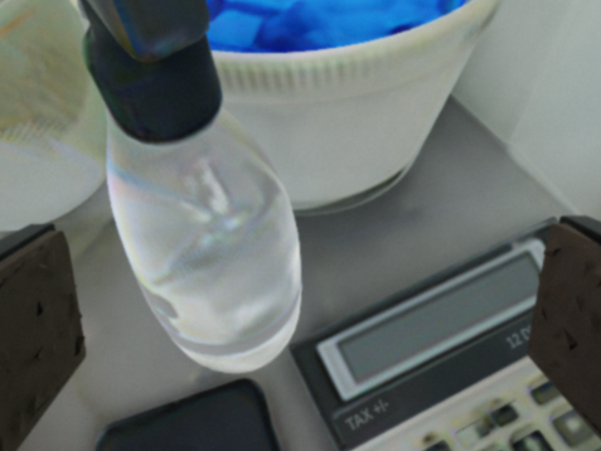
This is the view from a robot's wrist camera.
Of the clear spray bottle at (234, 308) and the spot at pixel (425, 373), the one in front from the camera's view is the clear spray bottle at (234, 308).
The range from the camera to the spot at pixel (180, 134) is 11.9 cm.
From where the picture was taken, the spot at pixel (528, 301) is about 22.9 cm away.
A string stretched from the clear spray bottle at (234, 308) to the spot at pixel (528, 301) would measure 14.7 cm.
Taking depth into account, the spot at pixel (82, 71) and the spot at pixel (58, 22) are 3.3 cm apart.
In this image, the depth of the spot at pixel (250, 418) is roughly 21.0 cm.
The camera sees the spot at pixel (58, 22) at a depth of 22.6 cm.
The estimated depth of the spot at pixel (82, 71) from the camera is 25.6 cm.
